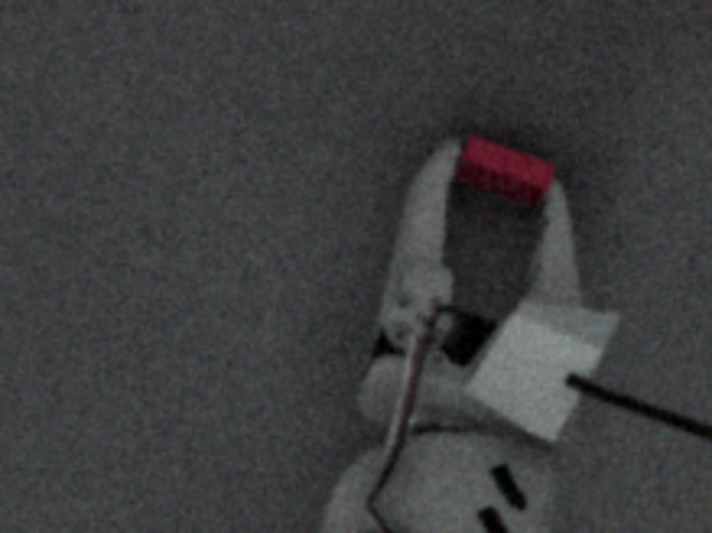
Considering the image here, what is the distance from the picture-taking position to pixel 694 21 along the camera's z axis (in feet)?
1.374

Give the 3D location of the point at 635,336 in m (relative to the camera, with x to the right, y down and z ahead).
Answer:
(0.106, 0.026, 0.460)

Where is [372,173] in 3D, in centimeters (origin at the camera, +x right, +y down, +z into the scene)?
(0.6, -3.5, 45.1)

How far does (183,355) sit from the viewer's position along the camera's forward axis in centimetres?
48.4

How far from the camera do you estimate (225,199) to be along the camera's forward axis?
46.1cm

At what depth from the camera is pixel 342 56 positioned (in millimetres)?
438

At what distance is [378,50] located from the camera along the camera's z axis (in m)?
0.435

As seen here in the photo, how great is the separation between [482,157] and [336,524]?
0.455 feet

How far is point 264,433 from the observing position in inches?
19.34

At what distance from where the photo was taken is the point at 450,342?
0.373 metres

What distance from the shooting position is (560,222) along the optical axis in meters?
0.417

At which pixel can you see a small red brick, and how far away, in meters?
(486, 173), 0.427 meters
